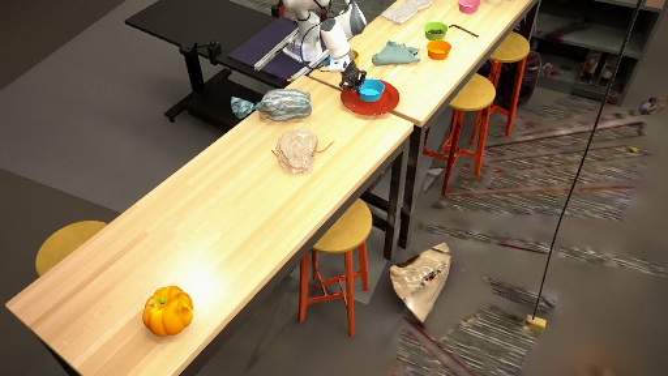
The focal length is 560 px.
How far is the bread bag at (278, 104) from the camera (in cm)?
236.2
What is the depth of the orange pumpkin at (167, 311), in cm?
169.2
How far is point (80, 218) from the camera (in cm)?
322.8
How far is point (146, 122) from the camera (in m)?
3.821
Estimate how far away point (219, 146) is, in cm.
225.3
